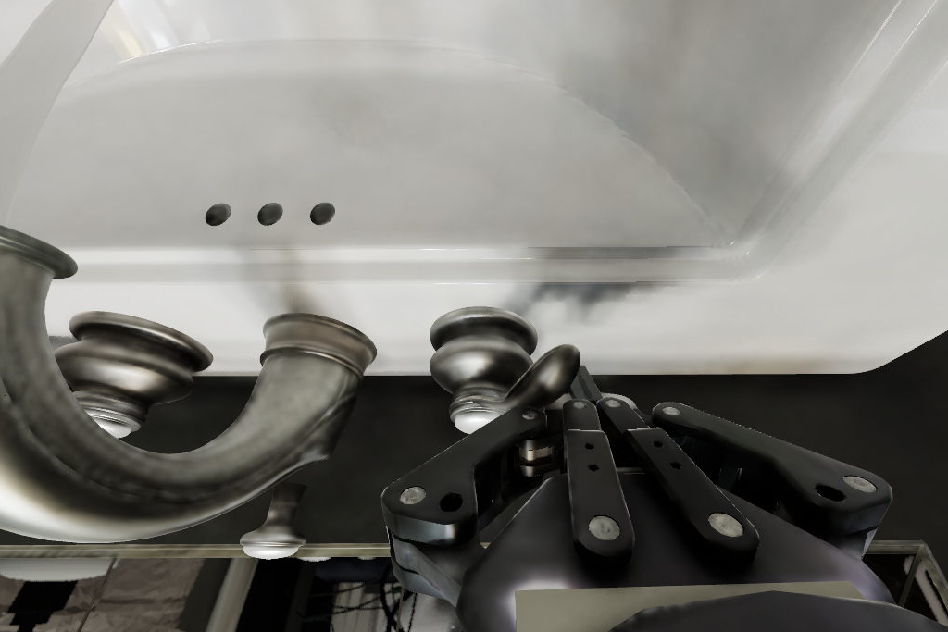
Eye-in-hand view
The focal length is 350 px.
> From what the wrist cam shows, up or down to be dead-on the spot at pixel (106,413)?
Down, toward the spot at pixel (106,413).
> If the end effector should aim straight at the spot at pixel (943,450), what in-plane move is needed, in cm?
Correction is 26.0 cm right and 7.0 cm down.
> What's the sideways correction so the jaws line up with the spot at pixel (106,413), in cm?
For the spot at pixel (106,413): 24.0 cm left.
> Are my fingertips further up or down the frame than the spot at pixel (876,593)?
The fingertips are further up in the frame.
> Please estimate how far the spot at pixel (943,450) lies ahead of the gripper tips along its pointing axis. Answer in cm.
3.6 cm or so.
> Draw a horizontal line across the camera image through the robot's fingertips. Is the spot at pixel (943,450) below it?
Yes.
